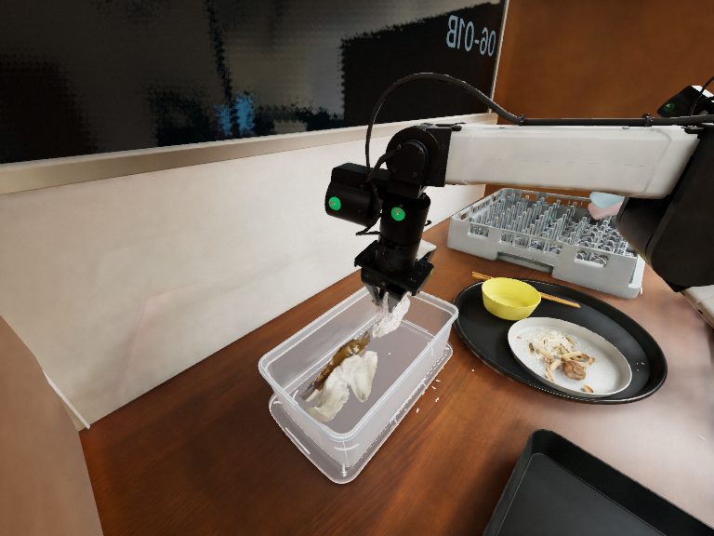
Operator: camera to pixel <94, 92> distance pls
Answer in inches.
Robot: about 15.0 inches
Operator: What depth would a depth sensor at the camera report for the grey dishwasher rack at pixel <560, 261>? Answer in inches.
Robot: about 29.4 inches
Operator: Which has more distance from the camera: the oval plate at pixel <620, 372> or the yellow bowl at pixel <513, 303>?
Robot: the yellow bowl
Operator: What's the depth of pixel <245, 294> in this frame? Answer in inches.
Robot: about 23.5 inches
